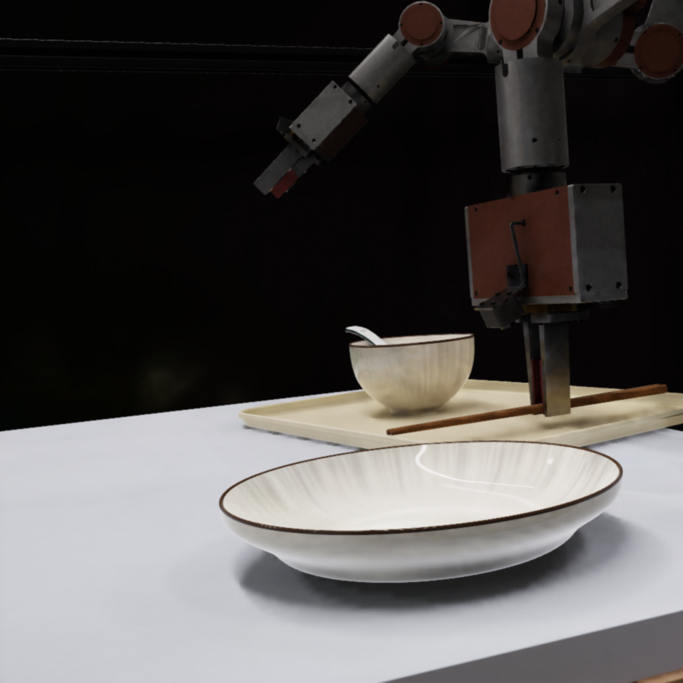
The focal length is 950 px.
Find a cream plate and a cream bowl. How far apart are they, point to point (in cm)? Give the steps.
Cream plate: at (467, 512), depth ≈ 46.8 cm
Cream bowl: at (427, 377), depth ≈ 83.3 cm
Offset across the image ≈ 6.1 cm
Depth offset = 83.3 − 46.8 = 36.5 cm
Total distance = √(offset across the image² + depth offset²) = √(6.1² + 36.5²) = 37.0 cm
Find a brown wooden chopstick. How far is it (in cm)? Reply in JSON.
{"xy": [452, 423], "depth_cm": 69.5}
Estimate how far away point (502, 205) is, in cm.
73.6
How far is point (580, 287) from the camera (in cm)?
66.1
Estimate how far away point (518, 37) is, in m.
0.716
